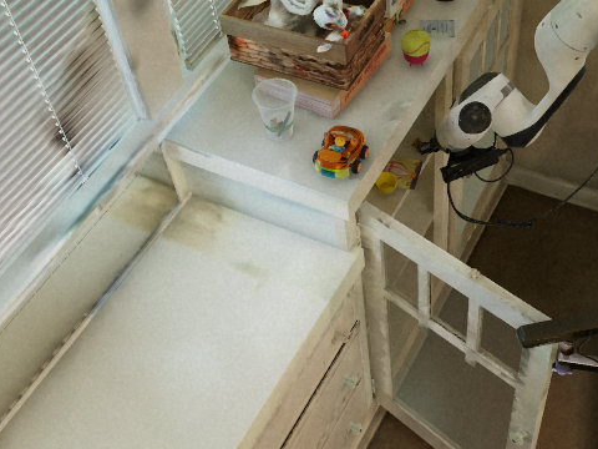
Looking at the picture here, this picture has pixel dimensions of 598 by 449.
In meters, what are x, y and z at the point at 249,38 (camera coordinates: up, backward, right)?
(0.398, -1.805, -0.105)

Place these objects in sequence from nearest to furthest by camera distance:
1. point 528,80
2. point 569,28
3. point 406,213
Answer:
point 569,28
point 406,213
point 528,80

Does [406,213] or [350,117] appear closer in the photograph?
[350,117]

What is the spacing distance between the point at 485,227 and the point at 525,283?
0.260 m

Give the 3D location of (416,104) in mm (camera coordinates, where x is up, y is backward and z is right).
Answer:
(262, -1858, 257)

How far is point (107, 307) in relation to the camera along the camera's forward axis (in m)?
1.835

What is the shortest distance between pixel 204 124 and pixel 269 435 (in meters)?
0.686

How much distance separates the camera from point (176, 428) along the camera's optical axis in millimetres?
1630

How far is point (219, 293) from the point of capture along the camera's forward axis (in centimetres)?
182.6

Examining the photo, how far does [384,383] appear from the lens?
7.636 feet

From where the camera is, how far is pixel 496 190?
119.10 inches

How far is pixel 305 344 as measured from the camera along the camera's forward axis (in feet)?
5.716

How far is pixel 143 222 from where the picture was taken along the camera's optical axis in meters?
1.895

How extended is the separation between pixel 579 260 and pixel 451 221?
1.790 feet

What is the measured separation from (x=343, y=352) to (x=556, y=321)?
2.182 feet

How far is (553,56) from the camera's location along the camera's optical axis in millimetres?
1672

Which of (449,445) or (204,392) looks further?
(449,445)
